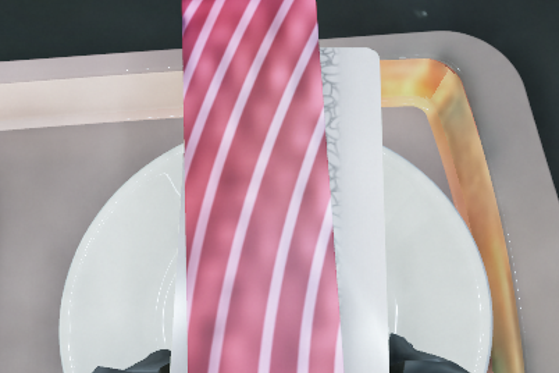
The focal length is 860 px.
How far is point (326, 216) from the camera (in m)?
0.136
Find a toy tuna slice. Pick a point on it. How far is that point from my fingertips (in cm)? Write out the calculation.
Where the fingertips would meet: pixel (282, 361), depth: about 16.1 cm
Toy tuna slice: pixel (253, 324), depth: about 13.1 cm
Ahead = object depth - fingertip depth = 13.1 - 16.1 = -3.0 cm
Right of the fingertips: about -0.4 cm
Down from the fingertips: about -0.7 cm
Straight-line distance = sqrt(ahead^2 + right^2 + down^2) = sqrt((-3.0)^2 + (-0.4)^2 + (-0.7)^2) = 3.1 cm
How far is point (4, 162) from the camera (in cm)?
22.2
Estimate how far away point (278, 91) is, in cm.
14.4
